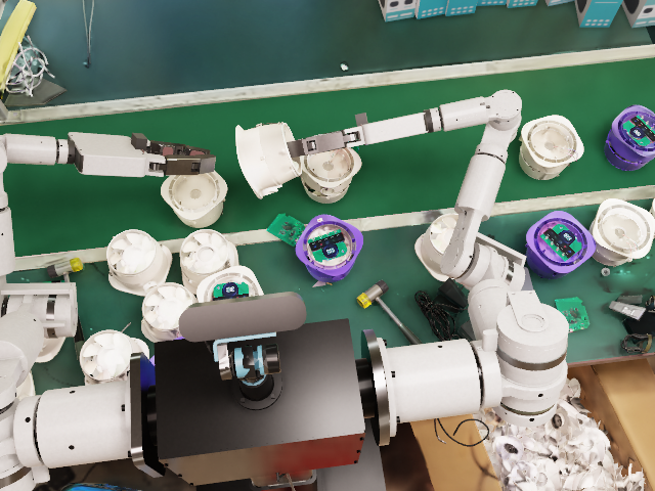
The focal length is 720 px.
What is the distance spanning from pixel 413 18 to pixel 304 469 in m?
1.39

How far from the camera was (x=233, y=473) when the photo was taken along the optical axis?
1155 mm

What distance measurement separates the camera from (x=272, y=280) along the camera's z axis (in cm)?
175.2

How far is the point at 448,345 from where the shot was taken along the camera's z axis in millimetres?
1099

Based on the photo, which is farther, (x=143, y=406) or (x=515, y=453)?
(x=515, y=453)

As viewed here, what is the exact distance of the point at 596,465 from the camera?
195.5 cm

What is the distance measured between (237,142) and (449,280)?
604 mm

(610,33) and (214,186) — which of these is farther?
(610,33)

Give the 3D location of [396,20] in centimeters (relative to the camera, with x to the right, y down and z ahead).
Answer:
(20.0, -65.1, 209.5)

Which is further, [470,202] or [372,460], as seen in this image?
[372,460]

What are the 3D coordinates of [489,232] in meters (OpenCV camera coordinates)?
(0.406, -0.032, 1.809)

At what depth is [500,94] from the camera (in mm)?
1464

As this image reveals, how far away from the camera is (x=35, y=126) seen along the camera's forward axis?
6.382ft

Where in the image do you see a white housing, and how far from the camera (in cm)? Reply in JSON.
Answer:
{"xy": [548, 139], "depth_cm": 184.2}

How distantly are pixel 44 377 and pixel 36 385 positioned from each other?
2.3 cm

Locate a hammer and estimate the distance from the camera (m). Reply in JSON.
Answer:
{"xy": [69, 264], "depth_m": 1.733}

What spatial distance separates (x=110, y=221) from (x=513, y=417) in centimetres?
114.3

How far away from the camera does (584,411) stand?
2050mm

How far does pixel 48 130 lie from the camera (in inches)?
76.38
